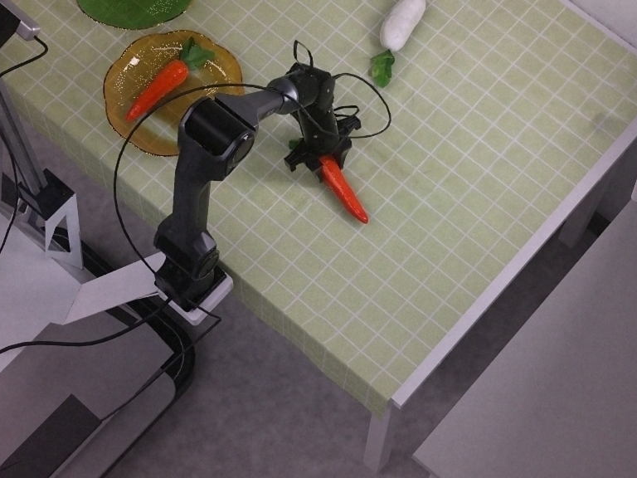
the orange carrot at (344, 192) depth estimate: 2.37 m
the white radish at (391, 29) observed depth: 2.46 m
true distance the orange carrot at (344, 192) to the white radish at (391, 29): 0.32 m
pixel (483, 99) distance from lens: 2.47 m
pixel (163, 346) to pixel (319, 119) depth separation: 0.62 m
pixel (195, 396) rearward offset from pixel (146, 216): 0.56 m
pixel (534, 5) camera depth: 2.54 m
